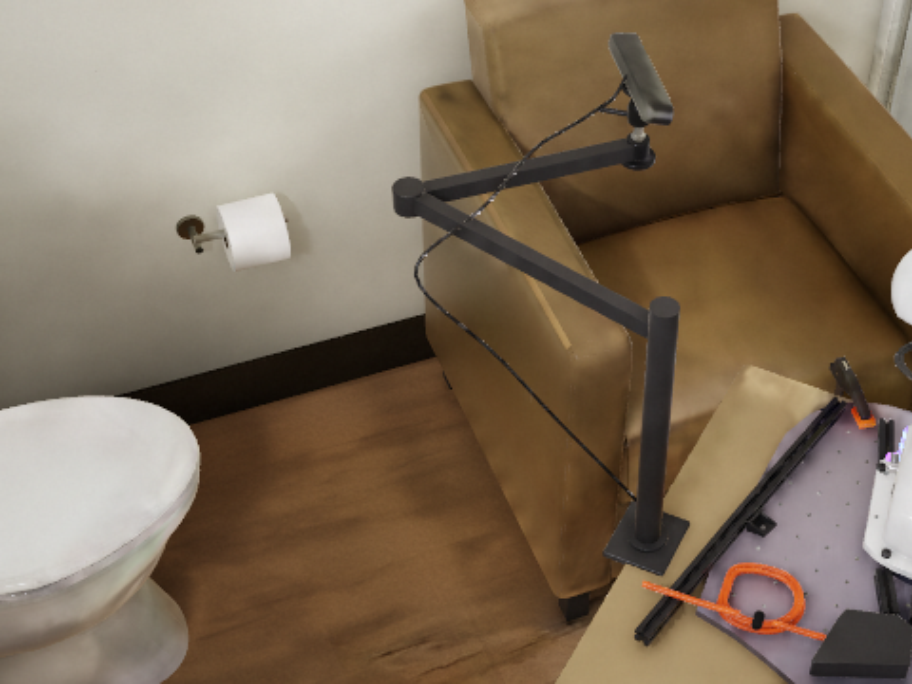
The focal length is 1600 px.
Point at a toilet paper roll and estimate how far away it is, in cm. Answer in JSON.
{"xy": [251, 240], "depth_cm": 279.3}
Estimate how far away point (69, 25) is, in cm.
251.0
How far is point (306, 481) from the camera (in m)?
3.102
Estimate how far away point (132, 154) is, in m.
2.719
